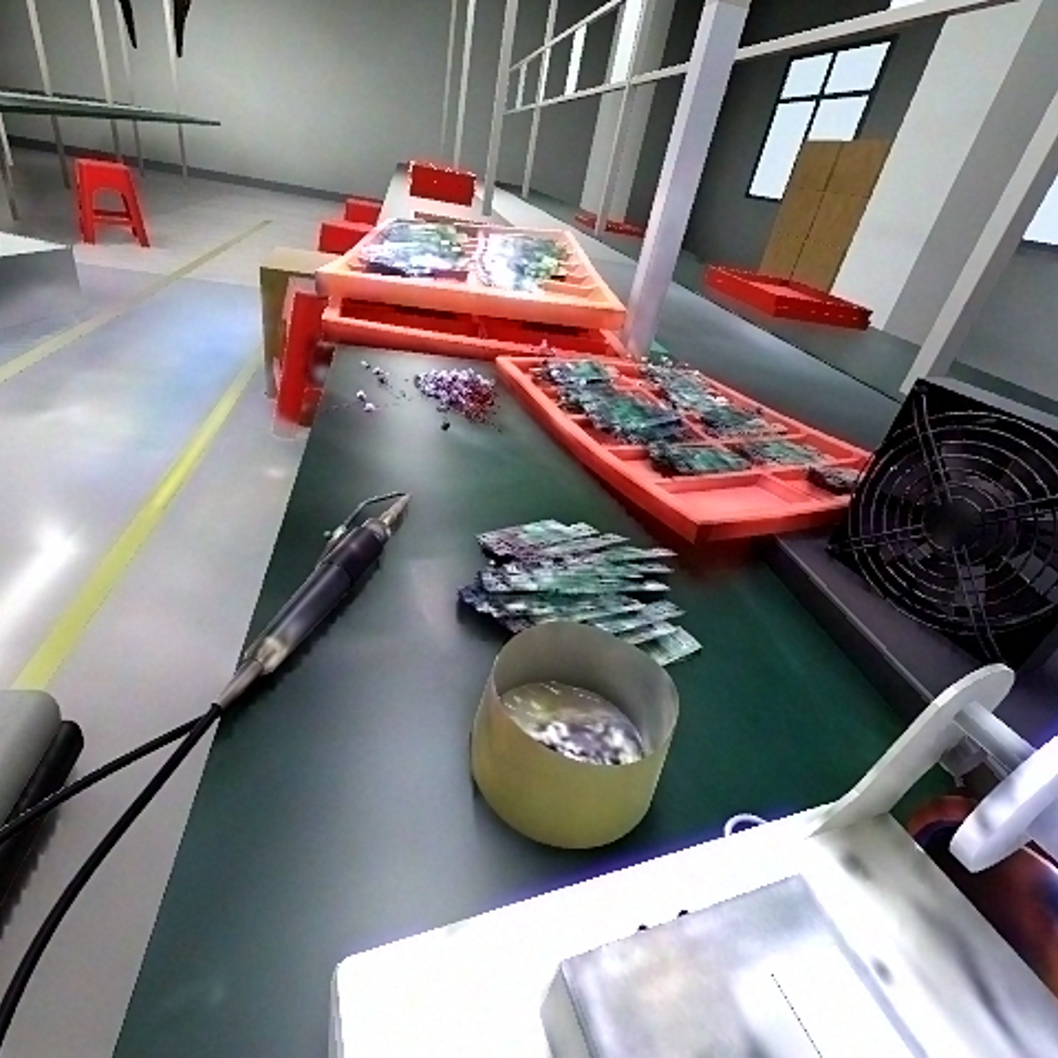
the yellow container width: 0.07 metres
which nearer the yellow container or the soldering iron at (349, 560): The yellow container
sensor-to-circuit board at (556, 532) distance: 0.41 metres
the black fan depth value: 0.32 metres
